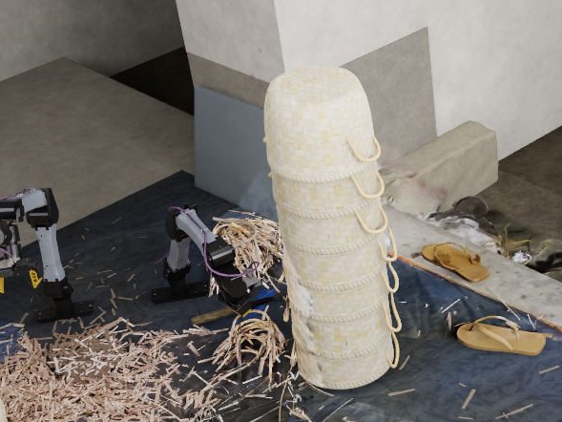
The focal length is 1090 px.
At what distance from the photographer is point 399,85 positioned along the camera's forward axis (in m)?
4.180

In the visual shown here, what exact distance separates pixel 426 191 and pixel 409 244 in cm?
46.6

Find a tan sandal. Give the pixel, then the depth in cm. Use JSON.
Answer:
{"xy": [468, 265], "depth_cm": 364.5}

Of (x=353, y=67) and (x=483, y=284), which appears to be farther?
(x=353, y=67)

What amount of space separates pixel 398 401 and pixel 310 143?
0.848 meters

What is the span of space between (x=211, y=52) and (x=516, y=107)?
4.513 ft

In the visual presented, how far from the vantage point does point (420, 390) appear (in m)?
3.161

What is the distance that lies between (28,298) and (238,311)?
3.101ft

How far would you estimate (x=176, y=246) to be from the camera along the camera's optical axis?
3.534 m

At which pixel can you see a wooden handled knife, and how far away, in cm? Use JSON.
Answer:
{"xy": [228, 312], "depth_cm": 360.7}

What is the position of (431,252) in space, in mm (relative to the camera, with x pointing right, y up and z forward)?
(517, -142, 3748)

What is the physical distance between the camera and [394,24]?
4.069 meters

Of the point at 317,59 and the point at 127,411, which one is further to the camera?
the point at 317,59

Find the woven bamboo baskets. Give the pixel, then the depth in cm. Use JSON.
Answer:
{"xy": [327, 232], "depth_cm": 288.9}

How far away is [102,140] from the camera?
196.05 inches

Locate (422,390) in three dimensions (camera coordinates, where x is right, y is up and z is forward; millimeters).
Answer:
(408, -517, 3159)

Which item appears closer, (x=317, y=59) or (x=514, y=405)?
(x=514, y=405)

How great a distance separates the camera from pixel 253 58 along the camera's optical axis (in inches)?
155.45

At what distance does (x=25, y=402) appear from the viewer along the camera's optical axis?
3332 mm

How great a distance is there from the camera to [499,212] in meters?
4.324
